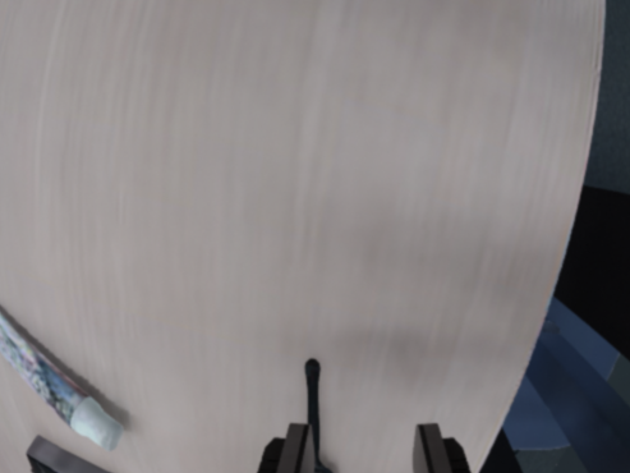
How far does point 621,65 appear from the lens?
701mm

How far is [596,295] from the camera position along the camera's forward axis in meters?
0.293

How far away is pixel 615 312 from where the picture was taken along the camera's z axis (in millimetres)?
257

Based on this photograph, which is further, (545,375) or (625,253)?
(545,375)

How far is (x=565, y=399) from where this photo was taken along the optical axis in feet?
1.455

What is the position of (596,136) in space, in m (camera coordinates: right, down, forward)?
(0.727, -0.289, 0.759)

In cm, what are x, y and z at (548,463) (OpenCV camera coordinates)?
(84.1, 82.4, 98.1)

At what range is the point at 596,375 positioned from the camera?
454 mm

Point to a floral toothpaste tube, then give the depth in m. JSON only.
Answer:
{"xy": [19, 352], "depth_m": 0.226}

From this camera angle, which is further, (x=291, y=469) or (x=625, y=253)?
(x=625, y=253)

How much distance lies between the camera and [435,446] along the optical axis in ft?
0.305

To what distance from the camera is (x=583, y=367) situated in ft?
1.570

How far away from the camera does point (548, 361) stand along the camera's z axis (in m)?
0.524

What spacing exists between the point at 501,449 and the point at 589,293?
17.64 inches

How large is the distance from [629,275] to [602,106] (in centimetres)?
78.5

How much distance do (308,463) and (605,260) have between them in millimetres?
350

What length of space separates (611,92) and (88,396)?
1200 mm
